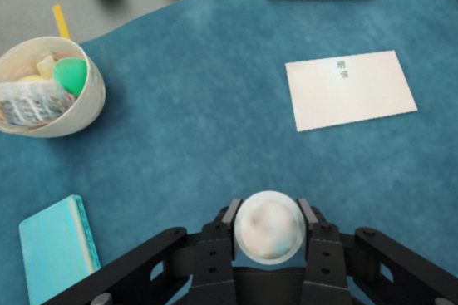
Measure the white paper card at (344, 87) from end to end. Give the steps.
Physical size ≈ 14.1 cm
Edges: (291, 97), (404, 77)
Size in the image = √((404 - 291)² + (97 - 77)²) = 115 px
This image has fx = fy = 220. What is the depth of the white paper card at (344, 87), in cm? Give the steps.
Distance from the camera = focal length · physical size / size in the image = 220 · 14.1 / 115 = 27.0 cm
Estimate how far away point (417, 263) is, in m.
0.08
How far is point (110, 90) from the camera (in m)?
0.28
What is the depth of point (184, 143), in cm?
26.0
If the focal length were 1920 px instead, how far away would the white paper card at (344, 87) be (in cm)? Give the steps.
Distance from the camera = focal length · physical size / size in the image = 1920 · 14.1 / 115 = 235.4 cm
